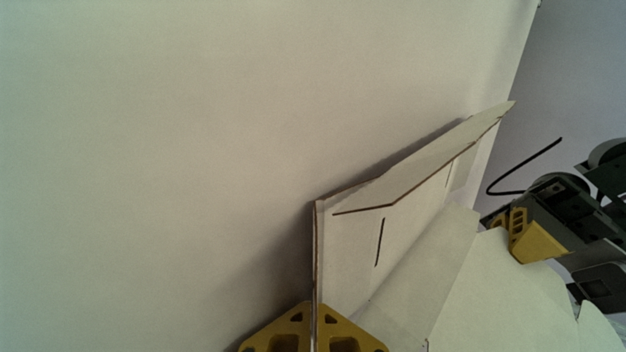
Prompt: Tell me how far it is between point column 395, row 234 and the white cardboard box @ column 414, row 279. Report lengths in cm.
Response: 4.7 cm.

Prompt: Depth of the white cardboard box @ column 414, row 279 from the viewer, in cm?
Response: 17.6 cm.

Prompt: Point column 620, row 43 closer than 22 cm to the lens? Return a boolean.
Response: False

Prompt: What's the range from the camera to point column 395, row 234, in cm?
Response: 15.9 cm.

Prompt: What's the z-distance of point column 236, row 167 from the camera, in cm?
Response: 6.8 cm.

